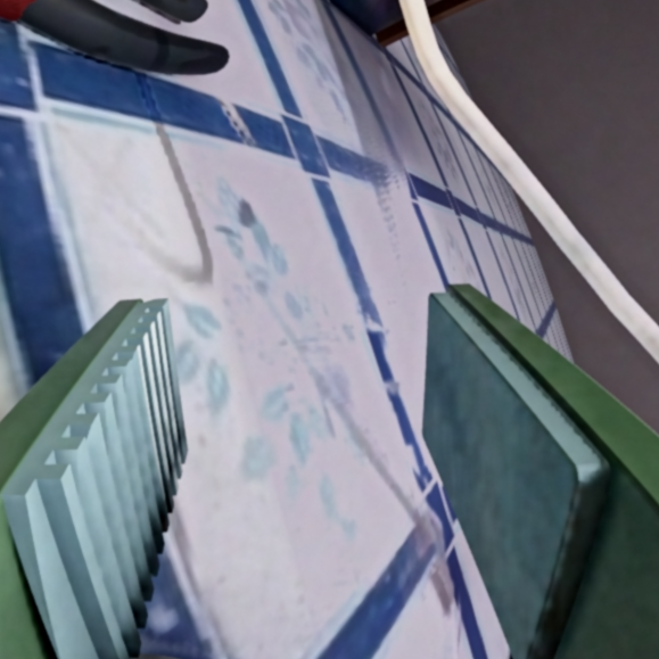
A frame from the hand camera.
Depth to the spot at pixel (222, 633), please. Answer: about 15 centimetres
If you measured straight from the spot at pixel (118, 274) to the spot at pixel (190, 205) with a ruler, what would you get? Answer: about 5 centimetres
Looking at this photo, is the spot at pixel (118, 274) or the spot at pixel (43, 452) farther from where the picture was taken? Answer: the spot at pixel (118, 274)
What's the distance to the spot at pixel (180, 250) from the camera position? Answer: about 19 centimetres
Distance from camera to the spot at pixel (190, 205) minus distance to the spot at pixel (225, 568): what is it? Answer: about 5 centimetres
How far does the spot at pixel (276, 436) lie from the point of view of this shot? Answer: about 20 centimetres
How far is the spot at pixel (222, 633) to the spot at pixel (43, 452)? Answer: about 13 centimetres
